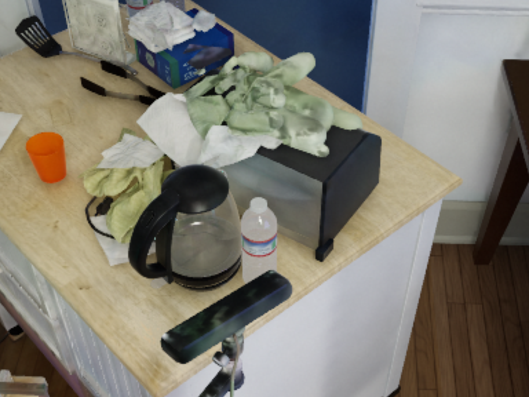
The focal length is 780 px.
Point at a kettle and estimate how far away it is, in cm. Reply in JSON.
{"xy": [188, 219], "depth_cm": 130.0}
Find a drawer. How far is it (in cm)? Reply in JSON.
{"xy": [7, 281], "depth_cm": 192.8}
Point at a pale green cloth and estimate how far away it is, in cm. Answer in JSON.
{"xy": [281, 108], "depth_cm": 140.7}
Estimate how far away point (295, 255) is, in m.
1.497
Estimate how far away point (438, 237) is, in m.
2.721
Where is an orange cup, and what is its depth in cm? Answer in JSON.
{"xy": [39, 150], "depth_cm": 161.7}
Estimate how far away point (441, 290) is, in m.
2.597
